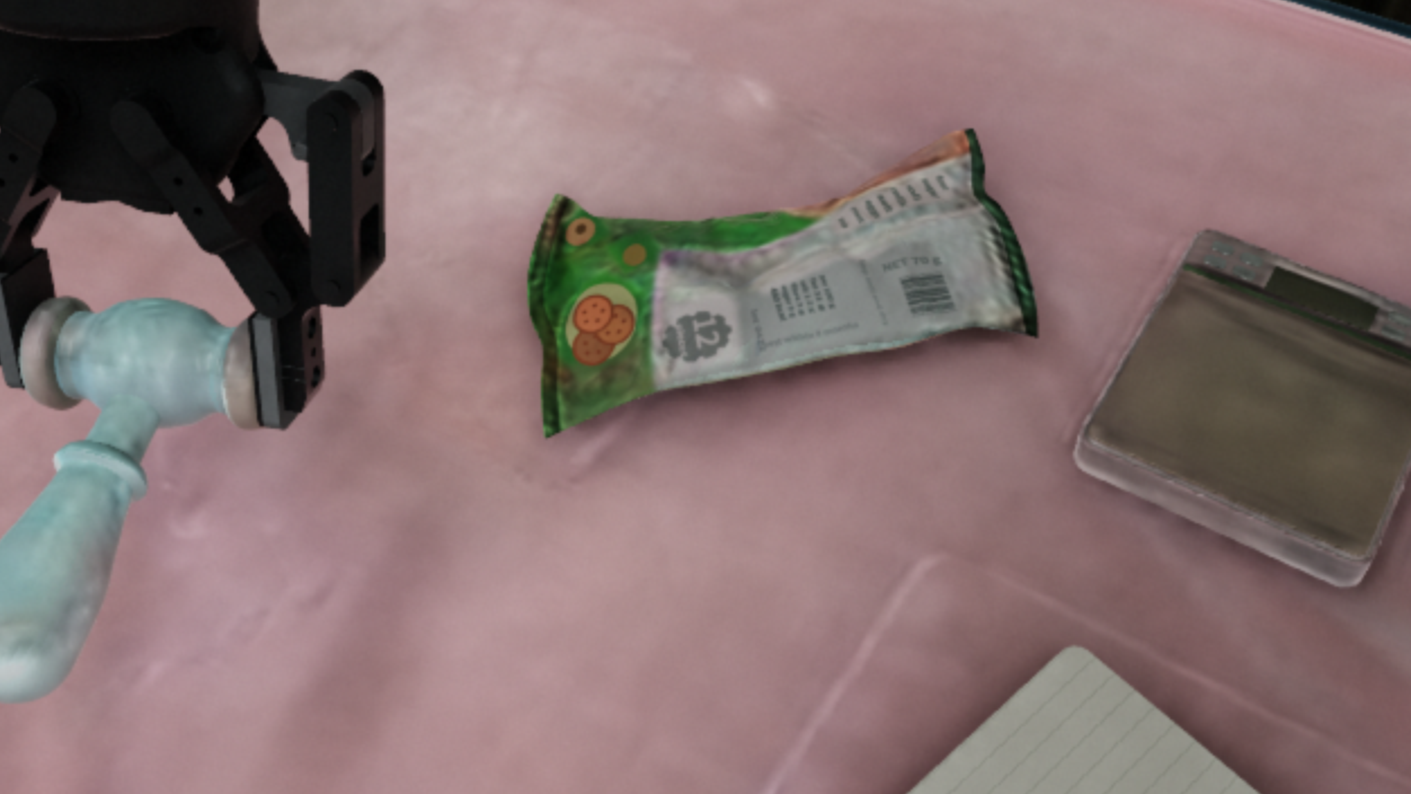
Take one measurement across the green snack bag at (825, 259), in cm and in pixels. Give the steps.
Real size: about 19.2 cm
Endpoints: (532, 320), (1009, 222)
Size in the image = sqrt((1009 - 532)^2 + (320 - 222)^2) = 487 px
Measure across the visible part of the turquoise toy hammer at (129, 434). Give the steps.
Real size: about 11.2 cm
Endpoints: (66, 678), (165, 297)
Size in the image = sqrt((165 - 66)^2 + (678 - 297)^2) = 394 px
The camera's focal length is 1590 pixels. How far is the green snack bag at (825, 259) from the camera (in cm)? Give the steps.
Depth = focal length * real size / size in the image = 1590 * 19.2 / 487 = 62.7 cm
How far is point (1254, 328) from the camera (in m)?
0.603
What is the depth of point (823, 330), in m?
0.584
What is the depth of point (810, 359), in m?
0.584
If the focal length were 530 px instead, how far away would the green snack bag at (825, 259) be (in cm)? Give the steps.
Depth = focal length * real size / size in the image = 530 * 19.2 / 487 = 20.9 cm
